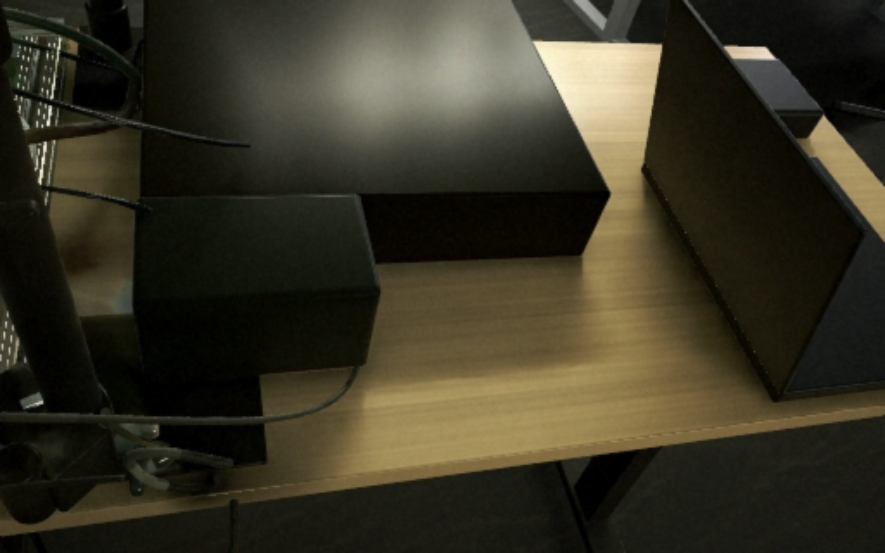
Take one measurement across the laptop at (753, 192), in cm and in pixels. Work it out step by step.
True size ≈ 38.9 cm
Opposite edges: (663, 34), (868, 392)
Apparent size = √((868 - 663)² + (392 - 34)²) = 413 px
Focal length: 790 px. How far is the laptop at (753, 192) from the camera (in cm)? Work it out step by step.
Distance = focal length × true size / apparent size = 790 × 38.9 / 413 = 74.4 cm
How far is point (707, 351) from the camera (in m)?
0.748
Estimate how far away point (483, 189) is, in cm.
70.6
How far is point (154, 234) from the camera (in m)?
0.583
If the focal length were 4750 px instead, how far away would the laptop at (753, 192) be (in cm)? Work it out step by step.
Distance = focal length × true size / apparent size = 4750 × 38.9 / 413 = 447.4 cm
